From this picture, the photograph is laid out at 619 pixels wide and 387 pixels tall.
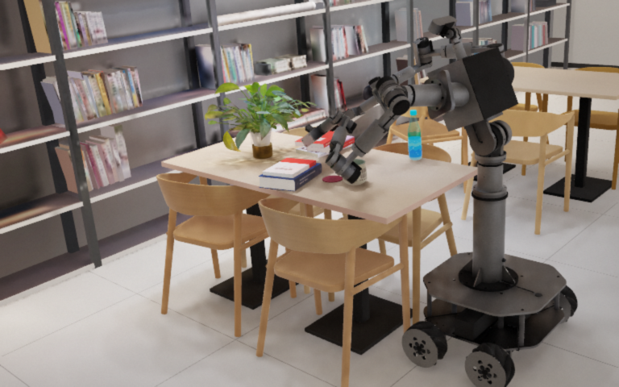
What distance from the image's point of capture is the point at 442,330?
115.61 inches

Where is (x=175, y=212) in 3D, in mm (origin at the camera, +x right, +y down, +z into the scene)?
(-658, 93, 3442)

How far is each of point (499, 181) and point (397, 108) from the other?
1.968 feet

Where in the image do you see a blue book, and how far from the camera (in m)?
(282, 183), 2.932 m

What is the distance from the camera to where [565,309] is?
3121 millimetres

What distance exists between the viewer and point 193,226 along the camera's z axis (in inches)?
136.23

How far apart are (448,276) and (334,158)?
83.7cm

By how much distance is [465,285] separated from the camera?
295.5 cm

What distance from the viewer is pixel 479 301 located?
282.2 centimetres

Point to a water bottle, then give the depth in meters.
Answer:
[412,139], 3.168 meters

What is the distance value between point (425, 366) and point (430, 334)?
149 mm

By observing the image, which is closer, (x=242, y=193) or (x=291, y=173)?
(x=291, y=173)

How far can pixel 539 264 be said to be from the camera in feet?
10.180

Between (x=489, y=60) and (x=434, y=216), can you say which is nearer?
(x=489, y=60)

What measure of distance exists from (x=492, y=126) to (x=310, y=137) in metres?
0.735

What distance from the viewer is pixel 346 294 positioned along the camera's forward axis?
108.74 inches

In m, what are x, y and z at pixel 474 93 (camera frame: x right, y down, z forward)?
(0.618, -0.373, 2.631)

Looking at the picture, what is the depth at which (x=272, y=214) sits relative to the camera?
9.016 ft

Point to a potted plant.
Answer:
(272, 93)

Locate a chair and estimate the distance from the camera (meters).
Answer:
(334, 263), 2.963 meters
